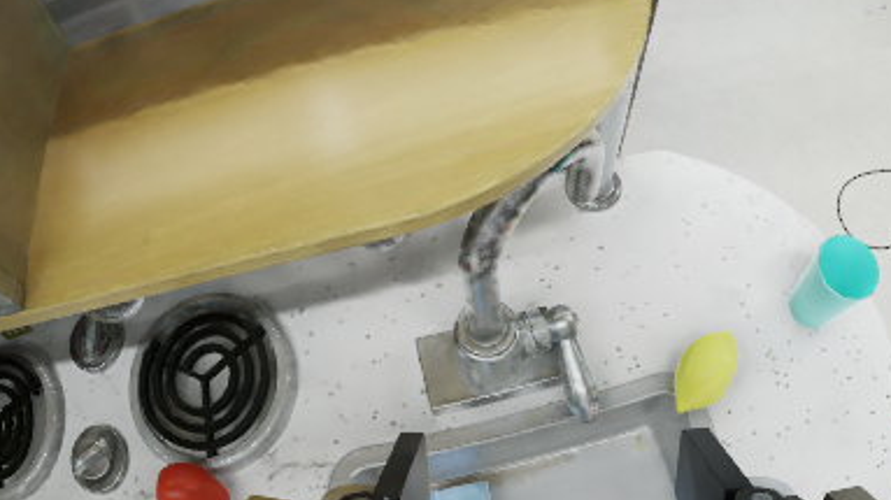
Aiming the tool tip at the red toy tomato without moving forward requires 8.4 in to the left and 4.7 in down.
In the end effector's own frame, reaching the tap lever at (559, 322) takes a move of 0.7 in to the right, 0.6 in down and 8.1 in forward.
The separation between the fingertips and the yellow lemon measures 9.3 in.
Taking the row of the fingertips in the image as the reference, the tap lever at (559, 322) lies above it.
